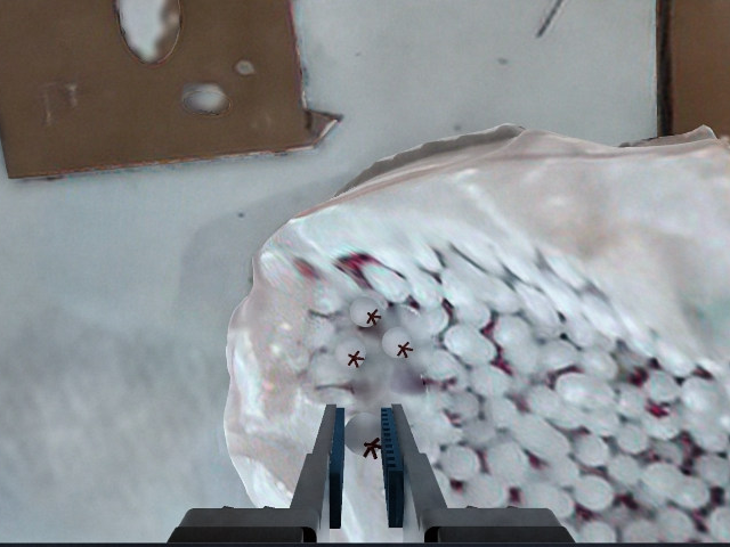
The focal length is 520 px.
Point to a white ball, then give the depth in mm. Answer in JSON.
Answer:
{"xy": [348, 352], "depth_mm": 236}

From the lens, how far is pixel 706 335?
0.20m

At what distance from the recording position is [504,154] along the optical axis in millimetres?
194

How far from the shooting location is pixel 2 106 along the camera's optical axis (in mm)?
238

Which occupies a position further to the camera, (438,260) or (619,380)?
(619,380)

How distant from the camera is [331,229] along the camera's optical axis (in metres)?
0.20

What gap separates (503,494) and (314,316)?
0.12m

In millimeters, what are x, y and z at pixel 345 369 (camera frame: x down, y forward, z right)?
(45, 242, -9)

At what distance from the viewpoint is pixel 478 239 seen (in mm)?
192

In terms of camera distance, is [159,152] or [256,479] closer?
[256,479]

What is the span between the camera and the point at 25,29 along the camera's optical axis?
0.778ft

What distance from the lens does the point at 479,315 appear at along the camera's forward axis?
0.24 meters

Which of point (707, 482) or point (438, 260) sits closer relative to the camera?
point (438, 260)

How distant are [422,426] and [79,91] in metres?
0.23

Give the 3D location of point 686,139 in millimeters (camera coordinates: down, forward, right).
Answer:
(-72, 283, 174)

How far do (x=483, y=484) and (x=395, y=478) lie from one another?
12.1 centimetres

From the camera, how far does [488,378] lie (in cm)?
24.6
